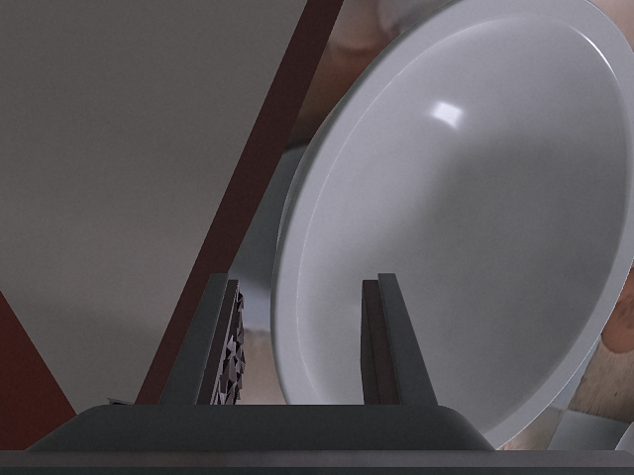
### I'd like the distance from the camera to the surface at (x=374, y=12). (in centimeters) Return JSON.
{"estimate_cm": 20.0}

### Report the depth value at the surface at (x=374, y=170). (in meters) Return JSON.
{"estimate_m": 0.213}

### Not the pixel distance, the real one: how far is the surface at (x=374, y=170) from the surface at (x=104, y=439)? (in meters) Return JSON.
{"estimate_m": 0.185}

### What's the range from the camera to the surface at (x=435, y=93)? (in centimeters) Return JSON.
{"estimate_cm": 21.0}

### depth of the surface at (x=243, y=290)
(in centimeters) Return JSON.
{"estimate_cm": 20.4}

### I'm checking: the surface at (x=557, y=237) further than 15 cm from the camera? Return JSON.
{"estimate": true}

